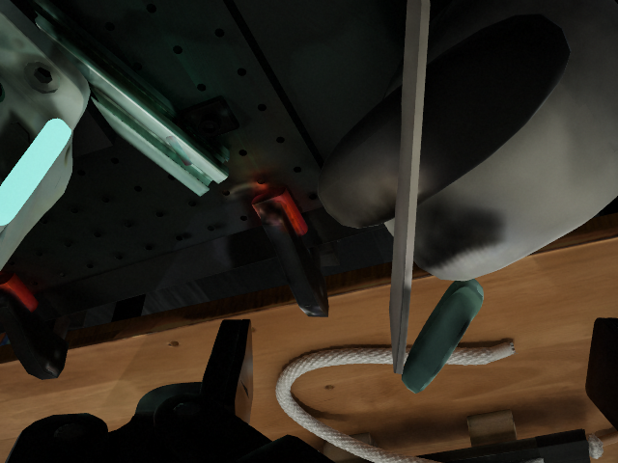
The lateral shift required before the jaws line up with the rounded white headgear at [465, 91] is 0.024 metres to the right.
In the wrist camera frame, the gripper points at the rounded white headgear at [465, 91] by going up.
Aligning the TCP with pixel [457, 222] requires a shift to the right.
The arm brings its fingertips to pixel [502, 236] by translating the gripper 0.048 metres to the right, 0.003 metres up and 0.075 metres forward.
